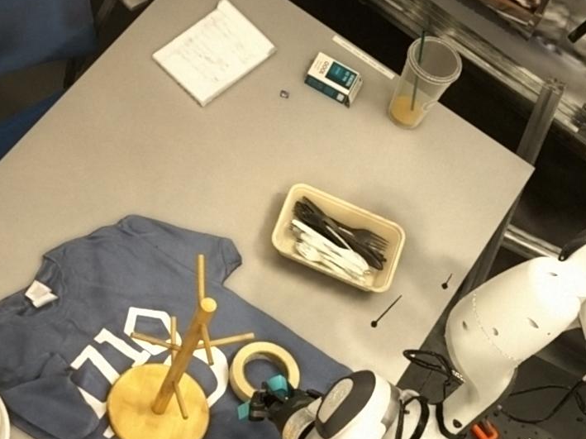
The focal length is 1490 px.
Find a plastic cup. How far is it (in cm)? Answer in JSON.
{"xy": [414, 107], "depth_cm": 275.6}
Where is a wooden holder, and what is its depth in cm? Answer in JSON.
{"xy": [154, 424], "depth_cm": 235.2}
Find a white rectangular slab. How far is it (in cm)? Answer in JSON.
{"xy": [229, 44], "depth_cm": 276.7}
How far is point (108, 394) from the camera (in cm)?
235.3
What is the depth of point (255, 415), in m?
2.22
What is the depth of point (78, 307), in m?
2.42
